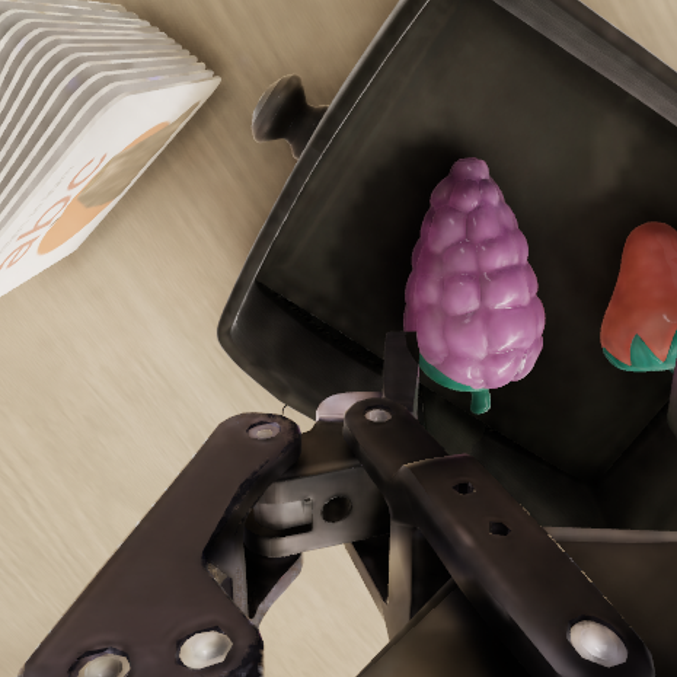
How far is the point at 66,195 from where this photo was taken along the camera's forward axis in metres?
0.196

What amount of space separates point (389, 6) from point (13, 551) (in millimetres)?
284

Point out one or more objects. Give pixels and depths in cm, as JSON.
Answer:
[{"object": "white board book", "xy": [24, 192], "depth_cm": 17.1}]

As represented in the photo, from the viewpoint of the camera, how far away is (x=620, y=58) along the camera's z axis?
18.3 centimetres

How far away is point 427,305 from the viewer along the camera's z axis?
233 millimetres

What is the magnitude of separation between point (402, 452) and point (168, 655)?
0.046m

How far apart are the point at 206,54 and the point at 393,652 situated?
22.2 centimetres

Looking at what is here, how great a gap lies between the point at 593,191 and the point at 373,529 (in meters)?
0.171

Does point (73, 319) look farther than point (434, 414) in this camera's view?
Yes

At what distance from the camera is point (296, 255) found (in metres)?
0.261

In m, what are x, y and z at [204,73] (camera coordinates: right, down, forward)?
(-0.044, -0.087, 0.235)

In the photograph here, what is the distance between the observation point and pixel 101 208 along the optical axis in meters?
0.256

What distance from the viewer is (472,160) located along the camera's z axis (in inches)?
9.14

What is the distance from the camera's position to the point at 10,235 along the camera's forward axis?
0.181 m

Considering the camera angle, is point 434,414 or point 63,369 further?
point 63,369

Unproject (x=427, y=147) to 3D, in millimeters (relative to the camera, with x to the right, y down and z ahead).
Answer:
(31, -66, 244)

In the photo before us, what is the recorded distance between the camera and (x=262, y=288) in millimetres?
268

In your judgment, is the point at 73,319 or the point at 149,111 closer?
the point at 149,111
